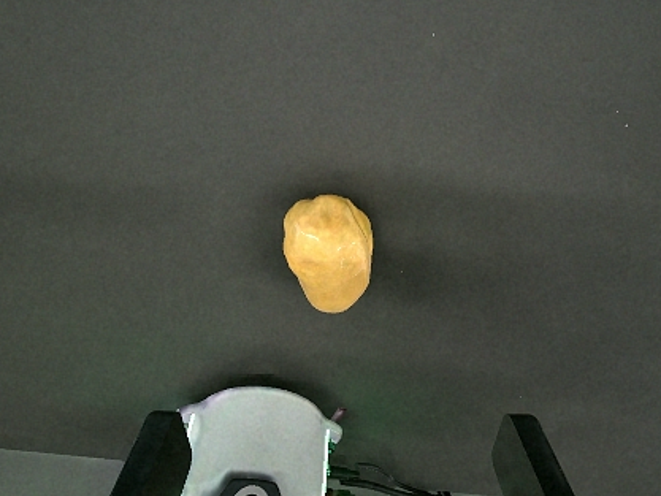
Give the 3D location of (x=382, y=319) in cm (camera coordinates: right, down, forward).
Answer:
(5.1, 6.9, 38.2)

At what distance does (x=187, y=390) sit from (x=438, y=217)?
34.6 cm

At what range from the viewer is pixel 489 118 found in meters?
0.26

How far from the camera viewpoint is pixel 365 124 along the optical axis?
0.27 meters

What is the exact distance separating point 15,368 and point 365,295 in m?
0.39

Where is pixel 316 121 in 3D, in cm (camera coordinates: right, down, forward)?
(-0.9, -8.5, 26.6)

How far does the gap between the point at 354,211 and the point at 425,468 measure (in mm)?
469

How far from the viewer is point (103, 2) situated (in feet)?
0.75

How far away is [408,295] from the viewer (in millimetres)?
362

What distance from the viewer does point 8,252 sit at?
1.114 ft

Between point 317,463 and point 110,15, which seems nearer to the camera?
point 110,15

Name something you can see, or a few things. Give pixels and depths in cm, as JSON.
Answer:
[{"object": "yellow potato", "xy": [325, 263], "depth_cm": 26.4}]

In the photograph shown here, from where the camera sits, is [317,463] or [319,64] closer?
[319,64]

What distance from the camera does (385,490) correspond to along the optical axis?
0.53 meters

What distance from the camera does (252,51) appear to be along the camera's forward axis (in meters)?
0.24

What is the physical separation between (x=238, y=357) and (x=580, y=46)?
39.1 centimetres

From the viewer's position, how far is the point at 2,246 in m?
0.34

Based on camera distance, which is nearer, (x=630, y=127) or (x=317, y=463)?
(x=630, y=127)
